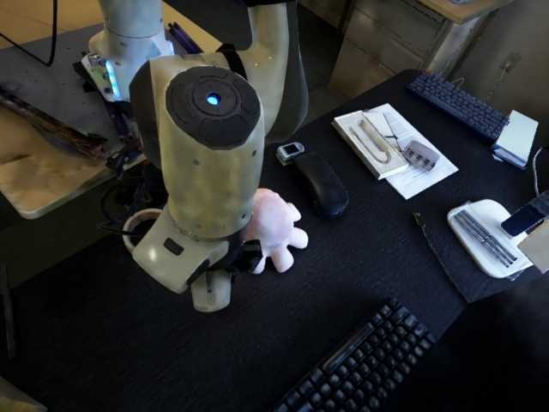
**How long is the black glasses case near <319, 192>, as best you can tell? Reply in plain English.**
About 16.8 centimeters.

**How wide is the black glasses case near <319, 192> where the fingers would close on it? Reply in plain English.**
I'd put it at 7.7 centimeters.

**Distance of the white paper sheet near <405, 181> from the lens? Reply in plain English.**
It's about 79.6 centimeters away.

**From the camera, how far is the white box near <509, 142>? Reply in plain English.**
Around 93.6 centimeters.

